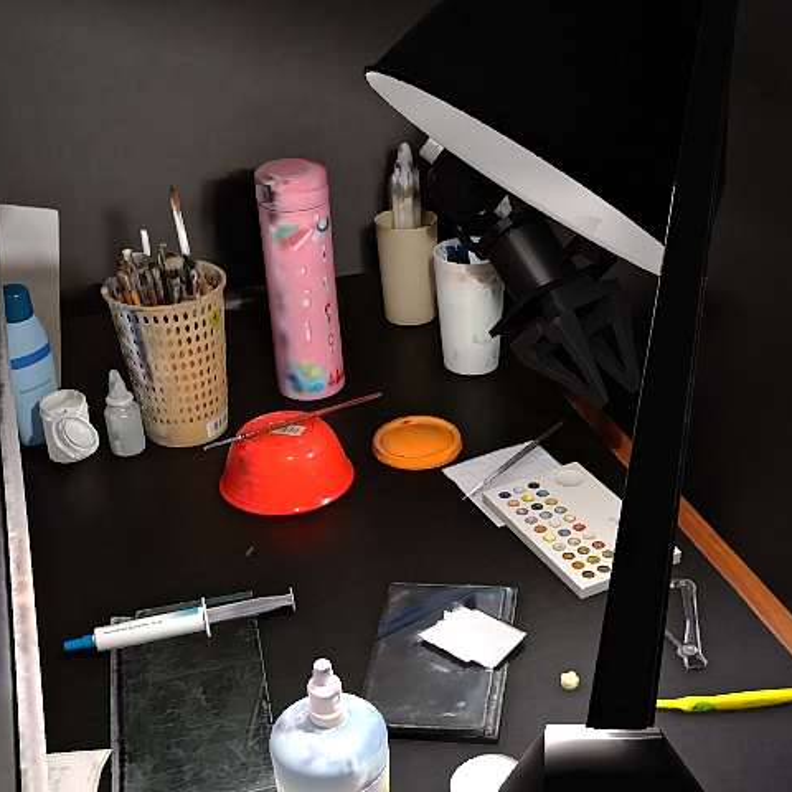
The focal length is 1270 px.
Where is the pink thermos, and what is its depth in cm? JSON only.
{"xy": [315, 339], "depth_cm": 118.6}
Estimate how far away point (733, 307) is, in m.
1.850
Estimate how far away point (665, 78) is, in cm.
50.3
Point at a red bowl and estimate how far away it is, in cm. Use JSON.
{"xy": [294, 471], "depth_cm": 104.0}
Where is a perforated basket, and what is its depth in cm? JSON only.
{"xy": [175, 358], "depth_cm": 108.7}
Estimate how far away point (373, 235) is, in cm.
158.0
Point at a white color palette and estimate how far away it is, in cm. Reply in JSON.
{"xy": [535, 513], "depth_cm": 102.7}
